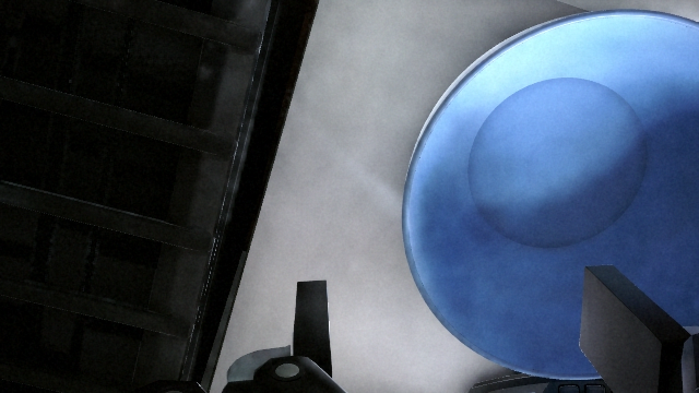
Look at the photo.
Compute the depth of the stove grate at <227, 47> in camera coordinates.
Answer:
Around 30.8 centimetres.
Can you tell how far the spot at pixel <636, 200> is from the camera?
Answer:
Around 36.4 centimetres.
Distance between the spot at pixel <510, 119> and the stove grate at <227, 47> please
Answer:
Around 14.3 centimetres.
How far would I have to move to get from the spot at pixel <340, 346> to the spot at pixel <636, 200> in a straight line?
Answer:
Around 18.0 centimetres.
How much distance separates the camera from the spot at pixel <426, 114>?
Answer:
Around 35.1 centimetres.
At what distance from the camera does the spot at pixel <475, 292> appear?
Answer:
Around 35.8 centimetres.
